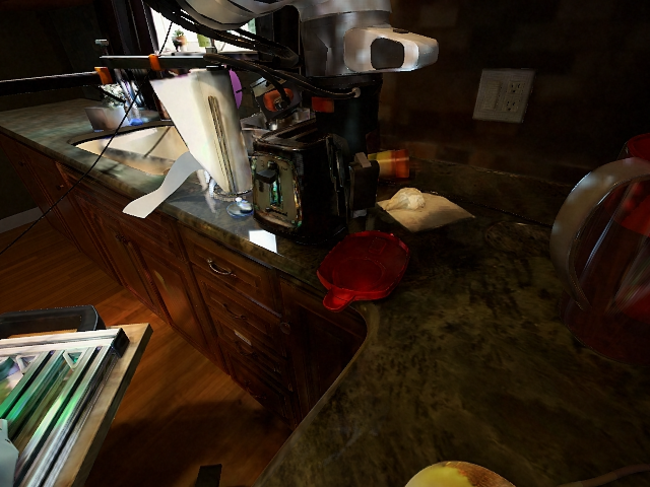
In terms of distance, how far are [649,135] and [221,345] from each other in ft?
3.79

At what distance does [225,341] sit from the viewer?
1078 millimetres

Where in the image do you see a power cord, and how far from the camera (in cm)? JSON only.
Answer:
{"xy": [616, 473], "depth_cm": 28.8}

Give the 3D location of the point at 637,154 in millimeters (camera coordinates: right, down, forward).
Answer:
(306, -87, 308)

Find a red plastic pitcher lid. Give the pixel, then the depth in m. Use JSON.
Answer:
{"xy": [376, 272], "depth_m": 0.534}

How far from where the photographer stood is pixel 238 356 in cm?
105.9

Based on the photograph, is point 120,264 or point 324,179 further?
point 120,264

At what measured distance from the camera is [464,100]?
0.84 m

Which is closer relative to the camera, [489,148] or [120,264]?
[489,148]

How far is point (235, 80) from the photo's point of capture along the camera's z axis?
1.01m

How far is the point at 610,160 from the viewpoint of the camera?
721 millimetres

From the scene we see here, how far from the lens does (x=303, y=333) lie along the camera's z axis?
27.79 inches

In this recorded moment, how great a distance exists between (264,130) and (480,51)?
58.6cm

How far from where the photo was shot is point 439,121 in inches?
35.48

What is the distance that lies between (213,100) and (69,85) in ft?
0.84

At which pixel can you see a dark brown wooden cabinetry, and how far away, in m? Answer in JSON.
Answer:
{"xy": [237, 363], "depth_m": 1.102}

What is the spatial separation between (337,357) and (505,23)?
83.5 centimetres

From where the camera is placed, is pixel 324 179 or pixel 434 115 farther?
pixel 434 115

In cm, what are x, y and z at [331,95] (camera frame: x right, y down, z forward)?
(0.5, -11.4, 24.3)

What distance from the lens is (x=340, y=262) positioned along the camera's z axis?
1.832 ft
